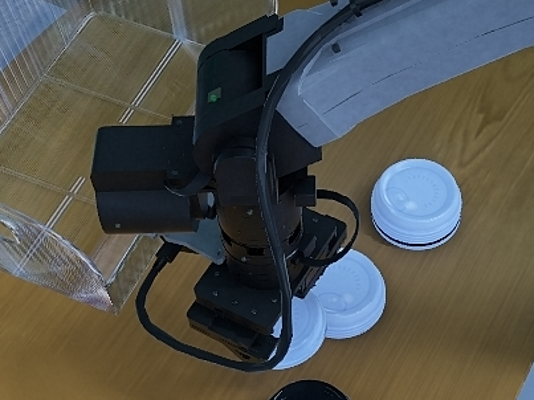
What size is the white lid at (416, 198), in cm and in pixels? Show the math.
Actual span ≈ 8.1 cm
Edges: (371, 198), (461, 198)
Span in the image = 461 - 371 = 90 px
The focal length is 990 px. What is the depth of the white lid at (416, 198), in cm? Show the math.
Depth = focal length · actual span / span in the image = 990 · 8.1 / 90 = 89.1 cm
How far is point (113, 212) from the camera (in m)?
0.625
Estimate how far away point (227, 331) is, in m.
0.713
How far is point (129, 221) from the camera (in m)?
0.630
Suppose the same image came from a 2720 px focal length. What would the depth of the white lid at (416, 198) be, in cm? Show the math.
Depth = focal length · actual span / span in the image = 2720 · 8.1 / 90 = 244.8 cm
